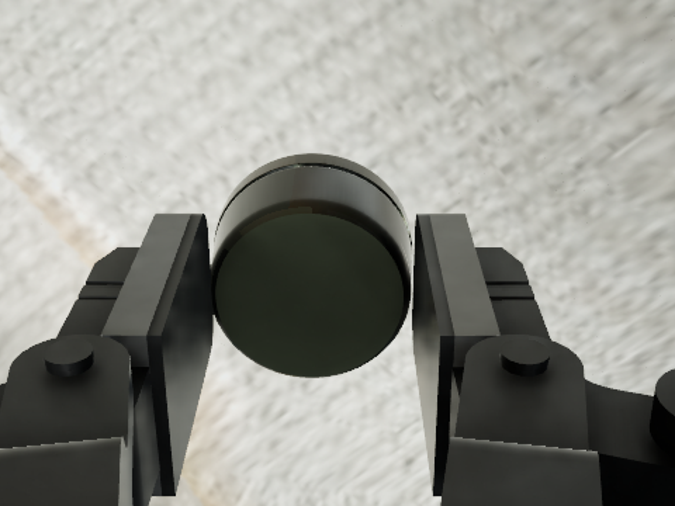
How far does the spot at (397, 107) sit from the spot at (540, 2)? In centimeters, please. ~5.4 cm.
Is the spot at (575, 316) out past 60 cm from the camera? No.
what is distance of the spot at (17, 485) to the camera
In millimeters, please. ~79 mm.
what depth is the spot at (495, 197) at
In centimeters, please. ~33.4 cm.
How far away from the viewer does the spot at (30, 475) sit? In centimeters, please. ~8.0 cm.
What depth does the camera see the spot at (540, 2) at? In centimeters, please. ~30.6 cm.
